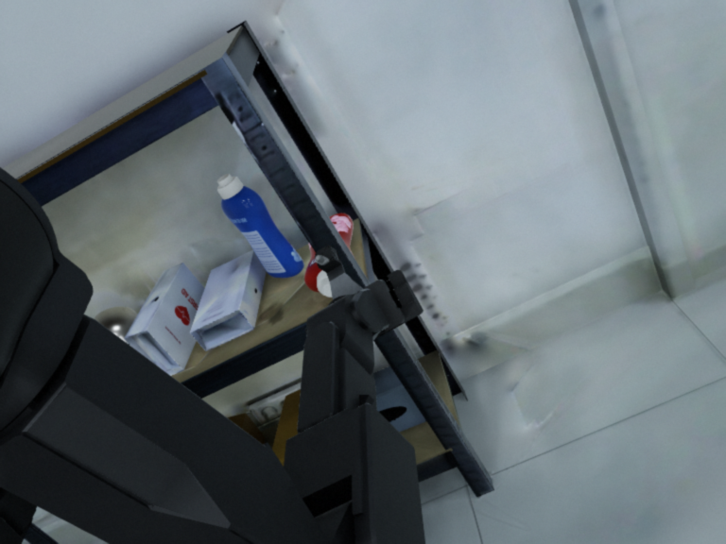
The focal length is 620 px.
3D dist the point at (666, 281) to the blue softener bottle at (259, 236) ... 95cm
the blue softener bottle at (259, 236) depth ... 120cm
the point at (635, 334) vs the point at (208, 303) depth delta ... 25cm
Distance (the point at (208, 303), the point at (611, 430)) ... 86cm
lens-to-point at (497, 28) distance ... 119cm
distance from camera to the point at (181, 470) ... 35cm
